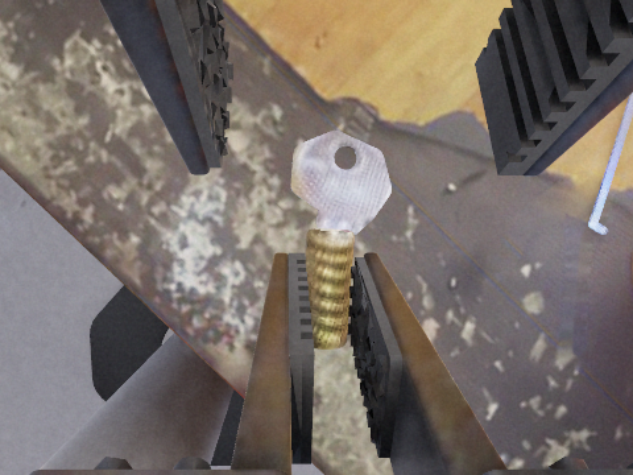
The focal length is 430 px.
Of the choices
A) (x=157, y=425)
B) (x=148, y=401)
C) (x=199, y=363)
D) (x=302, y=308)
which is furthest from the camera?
(x=199, y=363)

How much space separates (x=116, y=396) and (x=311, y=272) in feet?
1.91

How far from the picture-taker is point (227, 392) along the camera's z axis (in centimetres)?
76.2

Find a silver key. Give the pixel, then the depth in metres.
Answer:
(355, 199), 0.108 metres

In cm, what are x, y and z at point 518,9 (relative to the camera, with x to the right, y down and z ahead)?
(3.0, -3.4, 6.8)

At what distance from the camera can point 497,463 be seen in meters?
0.05

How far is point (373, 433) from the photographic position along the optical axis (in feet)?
0.26

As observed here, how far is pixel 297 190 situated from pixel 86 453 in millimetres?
447

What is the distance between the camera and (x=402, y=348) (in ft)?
0.23

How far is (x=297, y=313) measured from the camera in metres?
0.08

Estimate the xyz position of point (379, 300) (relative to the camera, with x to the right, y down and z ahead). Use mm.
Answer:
(12, 12, 86)

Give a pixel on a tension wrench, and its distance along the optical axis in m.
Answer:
(595, 218), 0.226 m

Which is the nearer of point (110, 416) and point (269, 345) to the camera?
point (269, 345)

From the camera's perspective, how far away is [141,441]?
1.508ft

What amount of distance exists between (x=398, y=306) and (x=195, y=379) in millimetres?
652

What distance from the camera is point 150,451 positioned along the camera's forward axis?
0.45m

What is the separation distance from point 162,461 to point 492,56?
504 mm

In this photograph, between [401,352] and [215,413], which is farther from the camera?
[215,413]

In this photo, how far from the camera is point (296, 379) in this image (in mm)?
68
